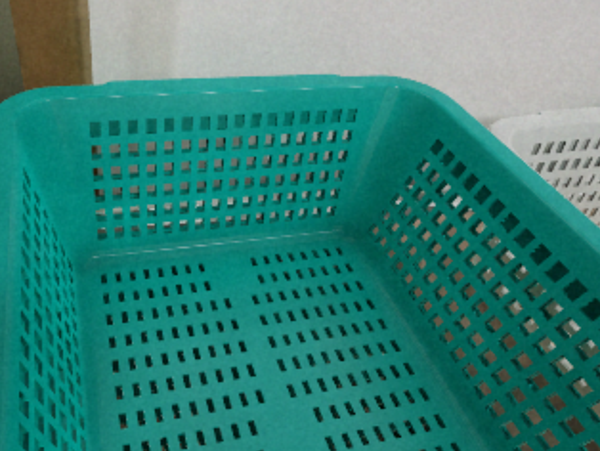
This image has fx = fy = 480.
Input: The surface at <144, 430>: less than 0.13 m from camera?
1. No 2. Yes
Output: 1. No
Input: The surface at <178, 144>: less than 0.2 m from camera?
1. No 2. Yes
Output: 1. No
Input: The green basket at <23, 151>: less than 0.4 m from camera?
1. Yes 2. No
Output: 1. Yes
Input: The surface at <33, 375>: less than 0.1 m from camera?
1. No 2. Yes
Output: 1. No
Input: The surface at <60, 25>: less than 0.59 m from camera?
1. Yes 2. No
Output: 1. Yes
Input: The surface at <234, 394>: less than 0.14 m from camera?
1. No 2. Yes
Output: 1. No
